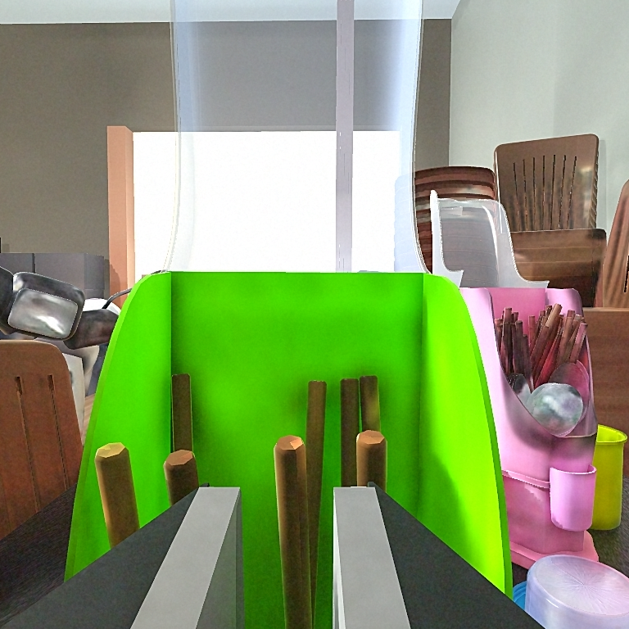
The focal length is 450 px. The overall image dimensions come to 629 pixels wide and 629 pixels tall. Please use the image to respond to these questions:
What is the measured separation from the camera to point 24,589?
1.330 ft

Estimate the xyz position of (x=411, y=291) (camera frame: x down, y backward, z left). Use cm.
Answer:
(-0.9, -17.4, -3.7)

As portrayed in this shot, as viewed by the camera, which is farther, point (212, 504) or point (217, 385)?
point (217, 385)

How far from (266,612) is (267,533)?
0.100 ft

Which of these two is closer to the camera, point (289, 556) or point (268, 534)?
point (289, 556)

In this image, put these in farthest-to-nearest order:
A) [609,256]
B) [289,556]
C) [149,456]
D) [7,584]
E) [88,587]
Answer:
[609,256] > [7,584] > [149,456] > [289,556] > [88,587]

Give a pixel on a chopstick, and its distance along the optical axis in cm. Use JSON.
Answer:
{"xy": [294, 586], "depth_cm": 10.7}

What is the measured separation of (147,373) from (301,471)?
7.6 cm

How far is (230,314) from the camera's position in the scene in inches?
6.77

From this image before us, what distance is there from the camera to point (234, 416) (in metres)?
0.172

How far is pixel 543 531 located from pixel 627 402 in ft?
3.126

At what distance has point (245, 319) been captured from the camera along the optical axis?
17.2 cm

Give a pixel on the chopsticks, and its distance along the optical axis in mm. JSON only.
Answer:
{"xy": [561, 345], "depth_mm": 480}

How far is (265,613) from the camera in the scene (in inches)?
6.82

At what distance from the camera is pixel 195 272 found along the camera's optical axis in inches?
6.75

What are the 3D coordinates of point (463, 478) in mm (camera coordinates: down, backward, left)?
(48, -130, -43)

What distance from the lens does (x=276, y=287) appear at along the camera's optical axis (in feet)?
0.565

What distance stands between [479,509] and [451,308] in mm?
61

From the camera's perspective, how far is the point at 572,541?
0.441 m
